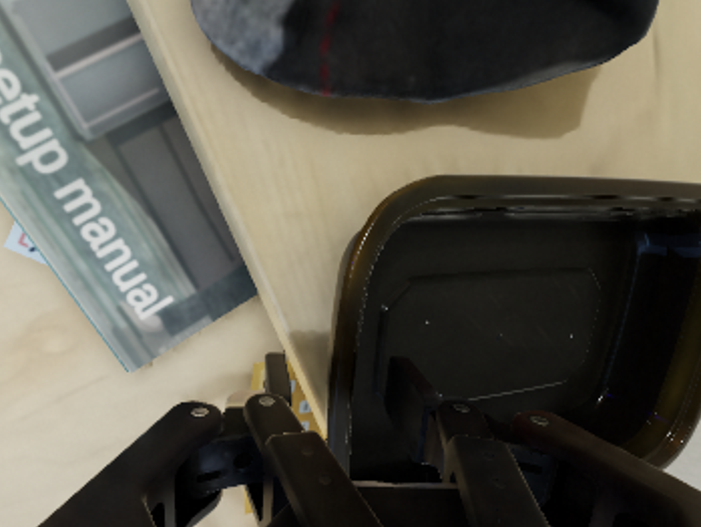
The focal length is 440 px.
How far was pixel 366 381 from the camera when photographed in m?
0.203

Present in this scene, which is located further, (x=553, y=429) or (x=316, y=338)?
(x=316, y=338)

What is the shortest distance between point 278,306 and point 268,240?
28 millimetres

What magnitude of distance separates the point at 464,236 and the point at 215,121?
0.122m

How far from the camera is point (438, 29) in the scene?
0.563 feet

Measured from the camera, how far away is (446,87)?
0.178 meters

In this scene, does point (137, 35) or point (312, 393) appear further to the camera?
point (312, 393)

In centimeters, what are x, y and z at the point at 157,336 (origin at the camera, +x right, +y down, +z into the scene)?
(-8.9, 3.4, 18.3)

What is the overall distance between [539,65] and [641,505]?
0.463 ft

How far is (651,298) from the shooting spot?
10.92 inches

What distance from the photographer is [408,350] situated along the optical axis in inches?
8.24

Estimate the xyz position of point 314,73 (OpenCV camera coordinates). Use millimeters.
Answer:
(-14, -58, 146)

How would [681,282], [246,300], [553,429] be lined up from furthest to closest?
[681,282]
[246,300]
[553,429]

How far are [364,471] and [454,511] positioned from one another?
0.426ft

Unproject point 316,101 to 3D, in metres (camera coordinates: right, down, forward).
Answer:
(-0.016, -0.058, 0.170)

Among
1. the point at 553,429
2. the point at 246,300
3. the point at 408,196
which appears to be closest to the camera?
the point at 553,429

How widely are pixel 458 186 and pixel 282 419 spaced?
9.5 cm

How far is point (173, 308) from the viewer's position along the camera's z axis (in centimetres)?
18.5

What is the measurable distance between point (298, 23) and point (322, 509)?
130mm

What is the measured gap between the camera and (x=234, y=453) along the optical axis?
105mm

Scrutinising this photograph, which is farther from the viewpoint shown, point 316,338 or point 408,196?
point 316,338

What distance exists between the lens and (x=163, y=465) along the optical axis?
3.23 inches

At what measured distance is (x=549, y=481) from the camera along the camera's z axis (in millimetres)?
120
